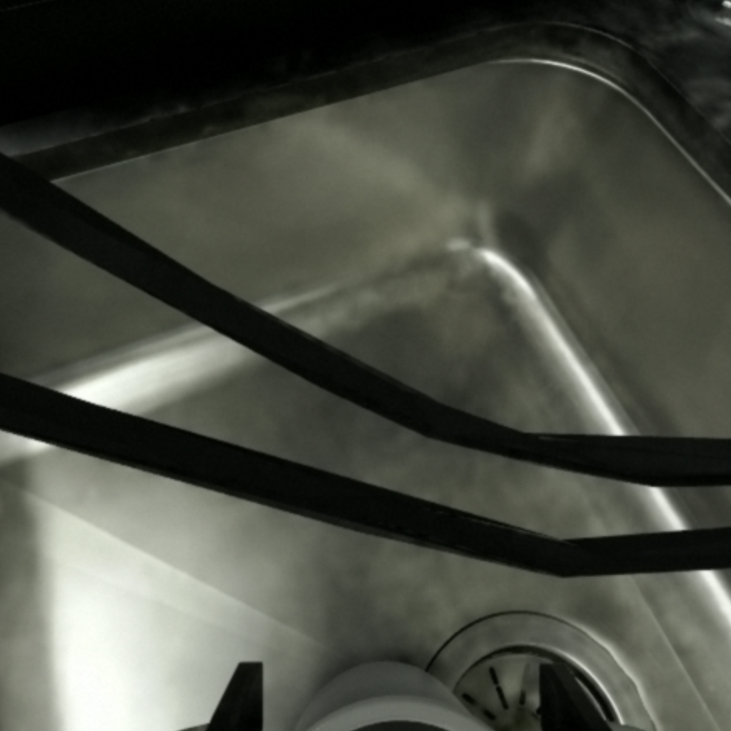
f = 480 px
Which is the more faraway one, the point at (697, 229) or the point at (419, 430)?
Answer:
point at (697, 229)
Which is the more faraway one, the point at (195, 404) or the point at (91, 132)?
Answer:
point at (195, 404)
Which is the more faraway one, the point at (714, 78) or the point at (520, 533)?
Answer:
point at (714, 78)
